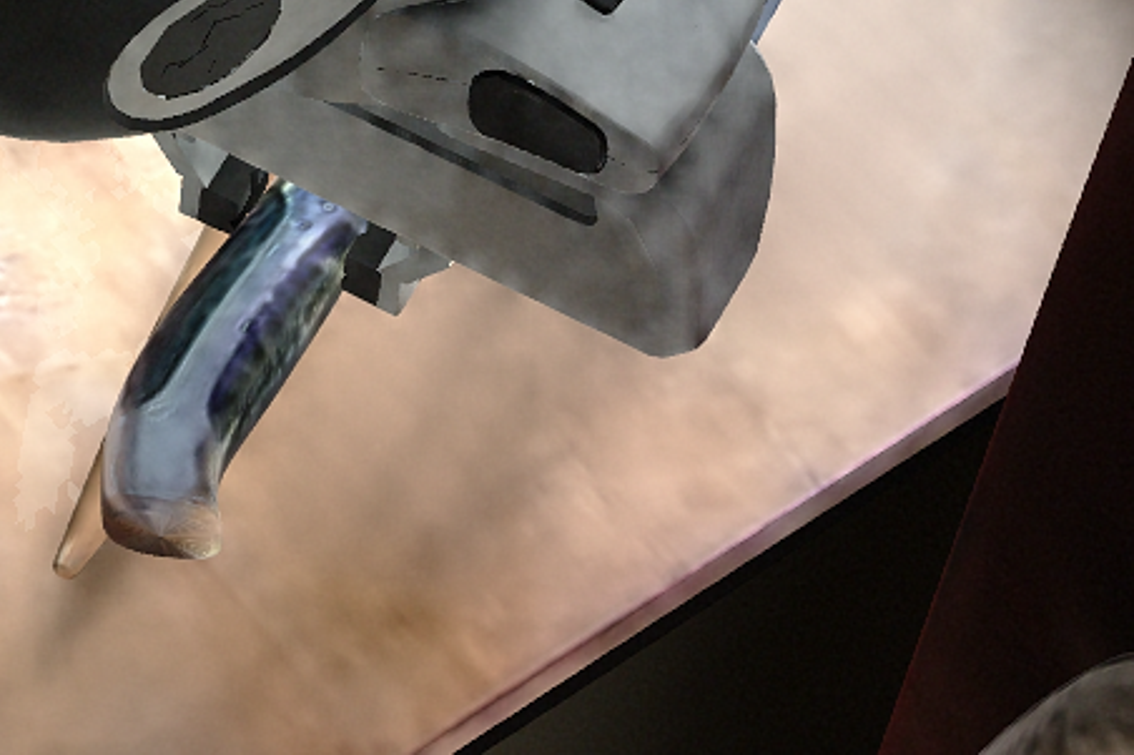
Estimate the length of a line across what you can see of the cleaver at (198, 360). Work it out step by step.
Physical size ≈ 3.1 cm
Endpoints: (150, 338), (275, 397)
Size in pixels = sqrt((275 - 150)^2 + (397 - 338)^2) = 138 px
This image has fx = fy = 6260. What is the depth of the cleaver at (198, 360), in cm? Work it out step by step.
Depth = focal length * physical size / size in pixels = 6260 * 3.1 / 138 = 140.6 cm
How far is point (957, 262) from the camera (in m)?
1.555
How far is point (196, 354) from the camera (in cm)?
140.3
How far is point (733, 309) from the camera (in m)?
1.541
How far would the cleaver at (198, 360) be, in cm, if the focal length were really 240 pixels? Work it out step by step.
Depth = focal length * physical size / size in pixels = 240 * 3.1 / 138 = 5.4 cm
